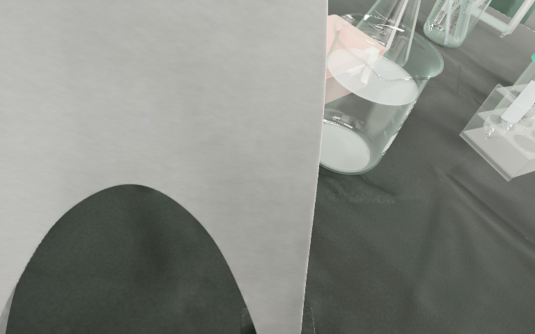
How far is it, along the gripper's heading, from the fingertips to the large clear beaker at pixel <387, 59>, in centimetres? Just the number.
24.4
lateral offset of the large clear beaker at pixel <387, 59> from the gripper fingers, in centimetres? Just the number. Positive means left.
-11.4
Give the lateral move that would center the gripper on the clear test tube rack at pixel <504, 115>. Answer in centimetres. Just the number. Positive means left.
-25.1
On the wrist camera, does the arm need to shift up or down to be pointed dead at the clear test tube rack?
up
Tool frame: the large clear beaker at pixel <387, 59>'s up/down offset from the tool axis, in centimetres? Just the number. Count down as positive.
-8.9
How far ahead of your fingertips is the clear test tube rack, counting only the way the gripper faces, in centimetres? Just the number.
27.3
